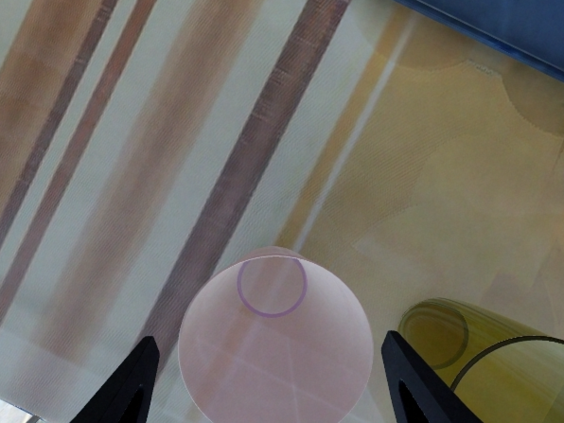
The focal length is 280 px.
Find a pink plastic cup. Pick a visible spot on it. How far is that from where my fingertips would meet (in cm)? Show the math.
Where the fingertips would meet: pixel (269, 342), depth ≈ 11.0 cm
Pink plastic cup: pixel (288, 371), depth ≈ 13.8 cm
Forward = object depth − fingertip depth = 13.8 − 11.0 = 2.8 cm
Right of the fingertips ≈ 0.9 cm
Down from the fingertips ≈ 3.0 cm
Total distance = √(forward² + right² + down²) = √(2.8² + 0.9² + 3.0²) = 4.2 cm
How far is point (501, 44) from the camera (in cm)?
16.0
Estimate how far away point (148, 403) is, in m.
0.102
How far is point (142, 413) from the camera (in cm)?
9.8
